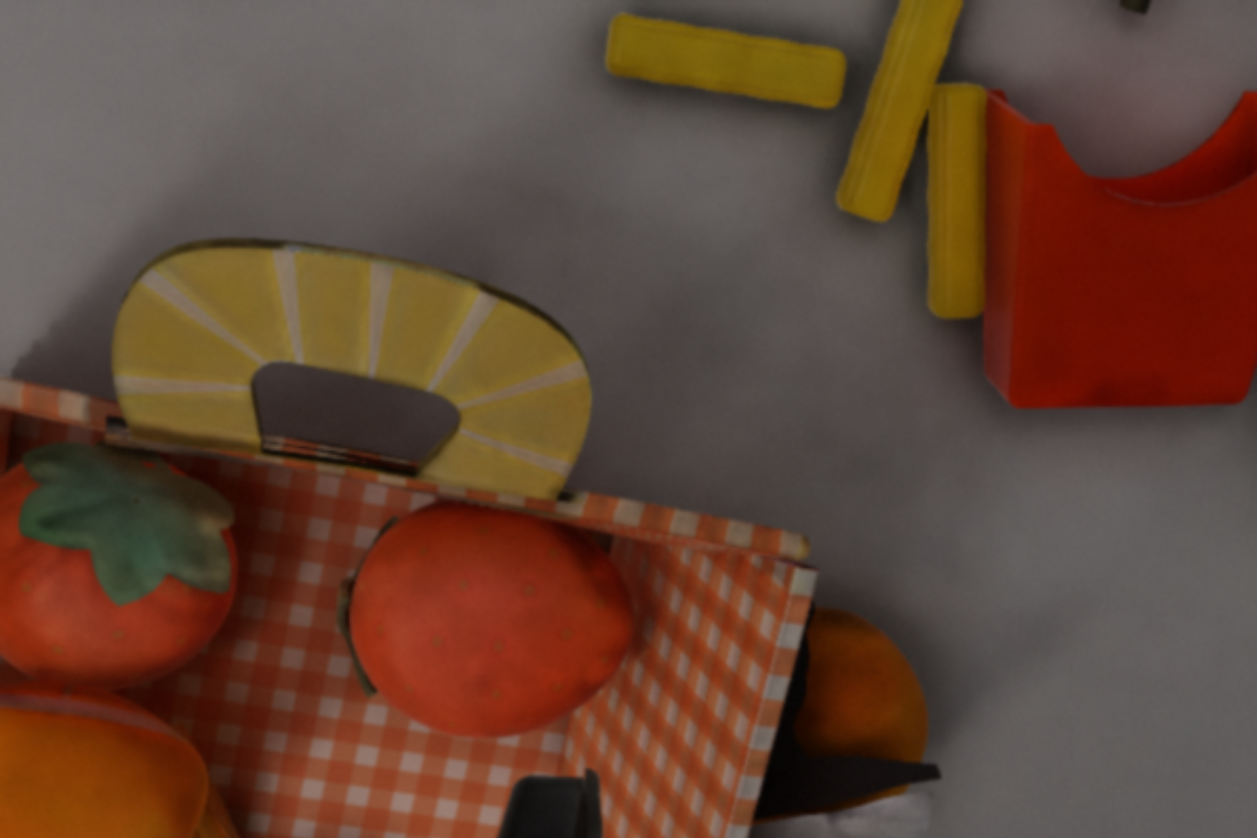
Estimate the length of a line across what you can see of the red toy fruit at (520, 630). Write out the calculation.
True span ≈ 6.1 cm
Edges: (339, 594), (626, 652)
Span in the image = sqrt((626 - 339)^2 + (652 - 594)^2) = 293 px
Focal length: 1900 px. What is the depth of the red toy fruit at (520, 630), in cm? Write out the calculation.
Distance = focal length * true span / span in the image = 1900 * 6.1 / 293 = 39.6 cm
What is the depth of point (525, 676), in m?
0.390
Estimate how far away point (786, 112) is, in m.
0.431
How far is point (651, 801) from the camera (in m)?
0.409
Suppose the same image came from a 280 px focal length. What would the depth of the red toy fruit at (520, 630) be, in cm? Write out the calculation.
Distance = focal length * true span / span in the image = 280 * 6.1 / 293 = 5.8 cm
